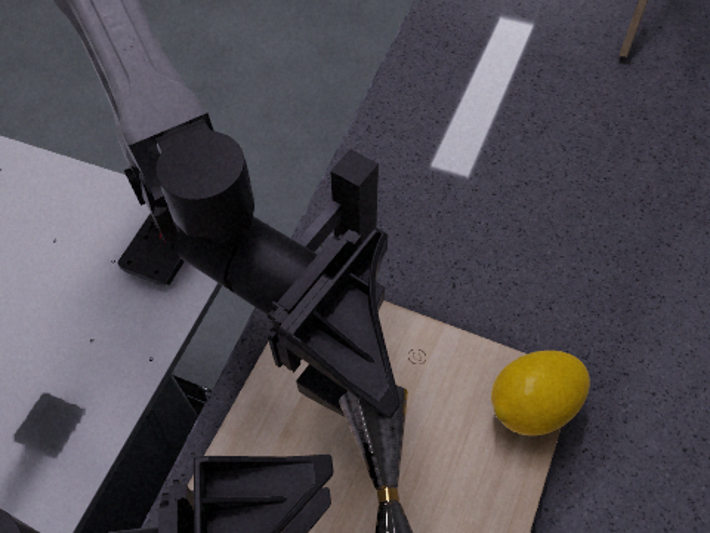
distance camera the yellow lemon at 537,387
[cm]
53.9 centimetres

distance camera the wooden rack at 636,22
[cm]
83.4 centimetres

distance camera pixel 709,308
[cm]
67.0 centimetres

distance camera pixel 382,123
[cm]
81.5 centimetres

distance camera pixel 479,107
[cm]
82.5 centimetres

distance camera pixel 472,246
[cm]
71.6 centimetres

